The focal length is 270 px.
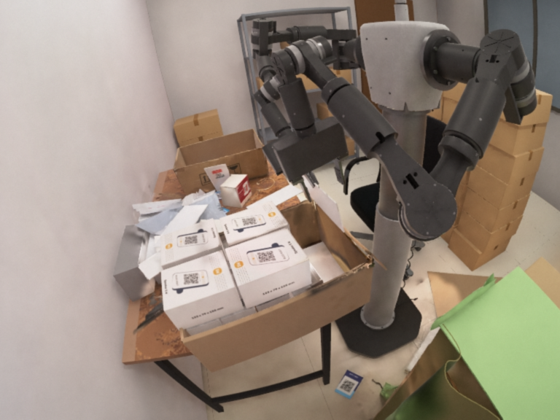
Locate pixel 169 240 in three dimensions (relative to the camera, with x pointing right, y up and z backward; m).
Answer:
(-0.288, -0.079, -0.663)

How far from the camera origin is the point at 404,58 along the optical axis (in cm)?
60.4

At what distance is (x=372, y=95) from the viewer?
0.806m

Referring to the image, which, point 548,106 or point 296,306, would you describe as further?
point 548,106

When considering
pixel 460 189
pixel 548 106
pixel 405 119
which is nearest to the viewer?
pixel 405 119

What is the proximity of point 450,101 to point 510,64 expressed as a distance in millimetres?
1432

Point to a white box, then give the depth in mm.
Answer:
[249, 224], 679 mm

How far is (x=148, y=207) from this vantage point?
3.438 ft

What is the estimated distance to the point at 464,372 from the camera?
0.364m

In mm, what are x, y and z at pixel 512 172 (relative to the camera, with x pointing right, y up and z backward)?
(1359, 219, -1161)

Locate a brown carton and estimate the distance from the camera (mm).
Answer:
(345, 294), 632 mm

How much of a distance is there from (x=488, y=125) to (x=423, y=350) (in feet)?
4.582

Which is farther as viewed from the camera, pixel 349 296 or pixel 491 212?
pixel 491 212

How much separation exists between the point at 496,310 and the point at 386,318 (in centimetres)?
105.6

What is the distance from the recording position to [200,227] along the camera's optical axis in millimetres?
691

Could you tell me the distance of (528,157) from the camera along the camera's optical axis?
3.763 ft

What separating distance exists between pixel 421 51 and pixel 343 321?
1.441m

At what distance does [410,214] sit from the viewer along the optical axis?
1.085ft

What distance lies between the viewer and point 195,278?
0.548 metres
